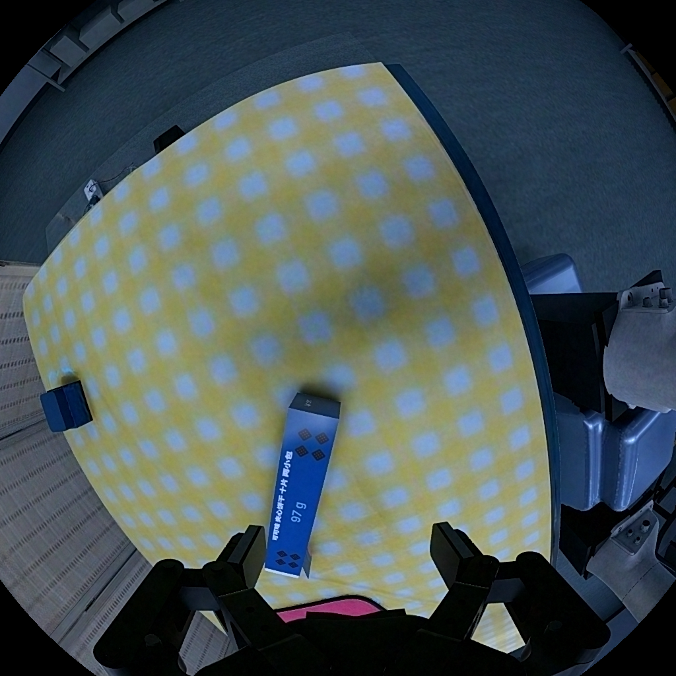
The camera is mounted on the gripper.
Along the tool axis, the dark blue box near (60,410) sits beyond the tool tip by 130 mm.
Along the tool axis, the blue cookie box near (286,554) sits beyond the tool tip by 163 mm.
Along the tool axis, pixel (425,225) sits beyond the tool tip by 115 mm.
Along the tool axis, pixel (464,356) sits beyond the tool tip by 145 mm.
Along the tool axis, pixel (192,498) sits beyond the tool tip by 206 mm.
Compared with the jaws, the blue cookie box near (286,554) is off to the left.
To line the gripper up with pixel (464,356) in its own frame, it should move 127 mm right and 104 mm up.
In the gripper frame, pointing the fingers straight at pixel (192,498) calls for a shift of 206 mm left and 91 mm down.
